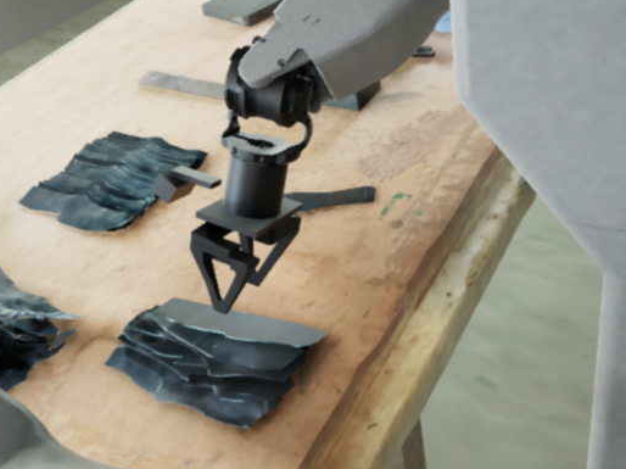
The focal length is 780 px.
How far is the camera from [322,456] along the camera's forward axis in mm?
706

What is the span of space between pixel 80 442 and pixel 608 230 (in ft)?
1.94

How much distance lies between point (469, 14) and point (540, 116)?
0.150 feet

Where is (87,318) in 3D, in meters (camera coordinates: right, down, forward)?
(-0.262, 0.098, 0.893)

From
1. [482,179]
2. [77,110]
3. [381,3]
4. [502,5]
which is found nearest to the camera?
[502,5]

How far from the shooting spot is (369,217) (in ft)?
3.15

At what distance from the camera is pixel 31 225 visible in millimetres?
1075

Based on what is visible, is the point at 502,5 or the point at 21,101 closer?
the point at 502,5

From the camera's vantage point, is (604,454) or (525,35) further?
(604,454)

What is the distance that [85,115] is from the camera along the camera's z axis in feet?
4.37

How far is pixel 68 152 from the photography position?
1231 mm

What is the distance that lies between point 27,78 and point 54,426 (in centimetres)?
94.5

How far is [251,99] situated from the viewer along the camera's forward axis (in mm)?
693

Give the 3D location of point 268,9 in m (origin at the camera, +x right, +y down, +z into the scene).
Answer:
(-0.088, -0.445, 1.539)

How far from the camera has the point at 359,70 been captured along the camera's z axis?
2.288 ft

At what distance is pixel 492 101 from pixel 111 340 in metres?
0.66

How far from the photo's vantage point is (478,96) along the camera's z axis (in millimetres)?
293

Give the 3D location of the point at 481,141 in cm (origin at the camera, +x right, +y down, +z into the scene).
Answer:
(22.8, -12.5, 105.8)

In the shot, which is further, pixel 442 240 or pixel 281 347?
pixel 442 240

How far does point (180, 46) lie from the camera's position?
1508mm

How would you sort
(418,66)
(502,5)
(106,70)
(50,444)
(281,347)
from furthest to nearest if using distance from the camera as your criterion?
(106,70)
(418,66)
(281,347)
(50,444)
(502,5)

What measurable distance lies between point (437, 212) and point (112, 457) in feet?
1.54

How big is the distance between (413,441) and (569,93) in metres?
0.98
